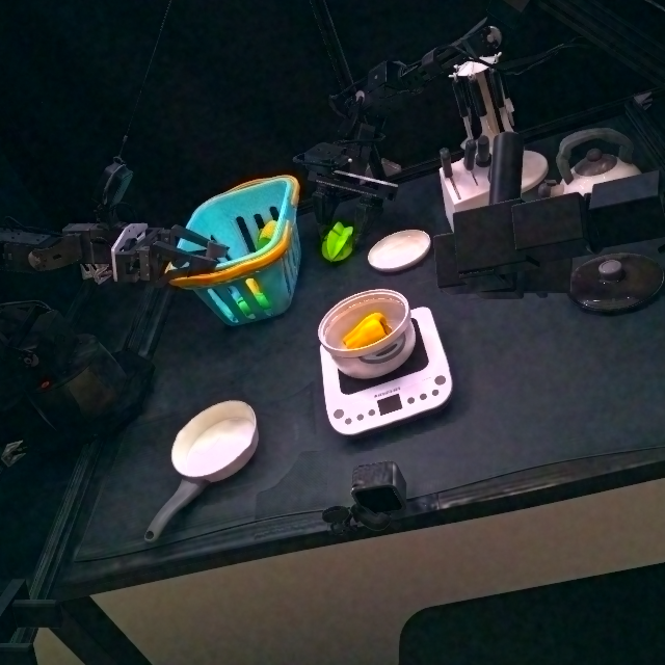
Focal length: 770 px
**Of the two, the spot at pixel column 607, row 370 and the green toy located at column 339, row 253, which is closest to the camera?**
spot at pixel column 607, row 370

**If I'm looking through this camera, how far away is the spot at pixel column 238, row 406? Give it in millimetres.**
984

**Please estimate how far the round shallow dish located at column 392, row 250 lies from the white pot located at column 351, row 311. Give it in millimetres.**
255

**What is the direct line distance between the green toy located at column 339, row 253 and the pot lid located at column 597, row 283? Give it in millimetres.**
424

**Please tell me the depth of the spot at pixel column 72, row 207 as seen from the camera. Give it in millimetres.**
1459

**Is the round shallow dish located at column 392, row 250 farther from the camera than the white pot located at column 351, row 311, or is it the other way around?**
round shallow dish

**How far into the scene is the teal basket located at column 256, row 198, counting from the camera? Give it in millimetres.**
1280

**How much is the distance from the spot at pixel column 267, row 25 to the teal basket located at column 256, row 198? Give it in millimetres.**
277

